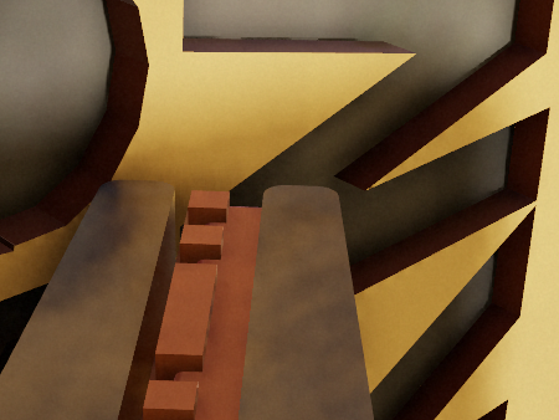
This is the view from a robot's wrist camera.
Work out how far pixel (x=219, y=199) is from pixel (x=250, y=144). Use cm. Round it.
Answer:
1 cm
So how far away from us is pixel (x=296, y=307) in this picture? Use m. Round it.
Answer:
0.06 m
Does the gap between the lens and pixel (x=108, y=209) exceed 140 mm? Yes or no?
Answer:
No
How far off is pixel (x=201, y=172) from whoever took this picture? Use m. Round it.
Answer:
0.08 m
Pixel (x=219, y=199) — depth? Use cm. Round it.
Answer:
7 cm
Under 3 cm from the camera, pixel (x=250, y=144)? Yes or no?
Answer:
No
